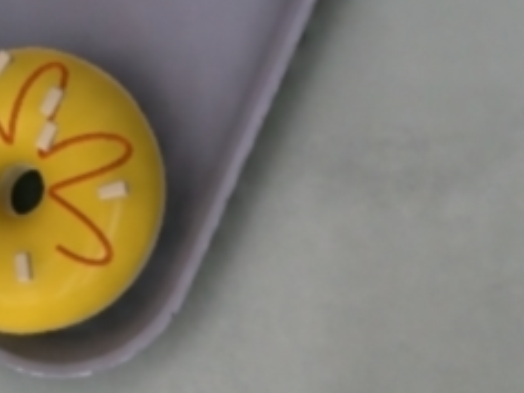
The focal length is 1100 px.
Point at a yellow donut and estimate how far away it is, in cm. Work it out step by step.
Pixel: (70, 99)
Edge pixels: (26, 47), (26, 332)
Span in pixels = 332 − 47 = 285 px
Actual span ≈ 6.6 cm
Distance = focal length × actual span ÷ span in pixels = 1100 × 6.6 ÷ 285 = 25.5 cm
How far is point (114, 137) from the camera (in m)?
0.247
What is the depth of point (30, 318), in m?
0.253
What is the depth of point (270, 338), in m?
0.268
